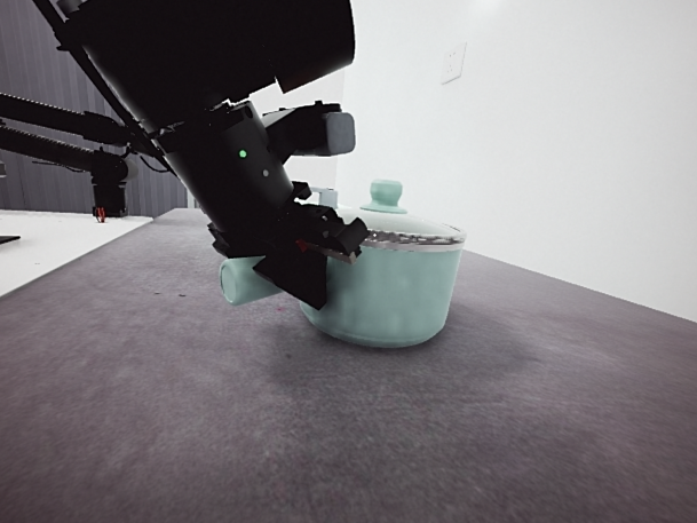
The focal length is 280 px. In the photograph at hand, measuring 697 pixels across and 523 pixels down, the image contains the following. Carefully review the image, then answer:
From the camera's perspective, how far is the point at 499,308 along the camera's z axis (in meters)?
0.368

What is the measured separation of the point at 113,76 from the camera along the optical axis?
0.119 m

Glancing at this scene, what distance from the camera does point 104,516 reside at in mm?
109

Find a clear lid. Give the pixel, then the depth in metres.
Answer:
[381, 218], 0.244 metres

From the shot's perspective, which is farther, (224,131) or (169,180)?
(169,180)

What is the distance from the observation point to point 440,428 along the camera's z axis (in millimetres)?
168

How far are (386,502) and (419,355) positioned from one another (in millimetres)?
127

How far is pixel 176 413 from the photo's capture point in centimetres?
15.8

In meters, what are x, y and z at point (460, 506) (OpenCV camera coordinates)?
(0.049, 0.108, 0.127)

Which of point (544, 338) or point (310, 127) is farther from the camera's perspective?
point (544, 338)

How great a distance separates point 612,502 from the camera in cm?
13.6

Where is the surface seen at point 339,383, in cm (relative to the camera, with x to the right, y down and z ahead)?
(-0.6, 8.4, 19.6)

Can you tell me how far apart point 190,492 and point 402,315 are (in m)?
0.165

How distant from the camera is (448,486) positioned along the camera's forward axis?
0.442 ft

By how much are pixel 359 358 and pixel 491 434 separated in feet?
0.322

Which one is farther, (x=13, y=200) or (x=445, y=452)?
(x=13, y=200)

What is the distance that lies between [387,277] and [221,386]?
0.446 feet

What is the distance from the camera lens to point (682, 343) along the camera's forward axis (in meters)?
0.320
